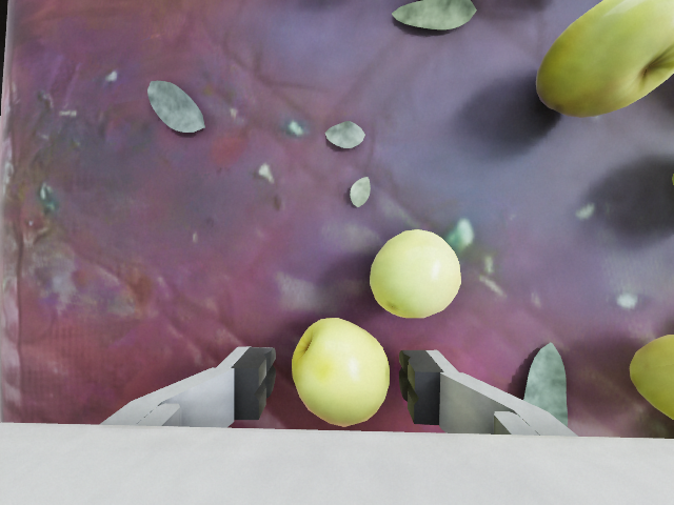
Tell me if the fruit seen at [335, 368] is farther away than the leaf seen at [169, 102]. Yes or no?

no

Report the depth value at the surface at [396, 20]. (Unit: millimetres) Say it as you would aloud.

ninety-seven millimetres

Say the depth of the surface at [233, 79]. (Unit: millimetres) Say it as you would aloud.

one hundred three millimetres

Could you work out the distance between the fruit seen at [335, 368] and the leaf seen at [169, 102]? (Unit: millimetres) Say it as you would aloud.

one hundred forty-seven millimetres

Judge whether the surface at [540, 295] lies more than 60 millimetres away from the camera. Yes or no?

yes

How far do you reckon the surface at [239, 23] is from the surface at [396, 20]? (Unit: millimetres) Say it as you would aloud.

seventy-eight millimetres

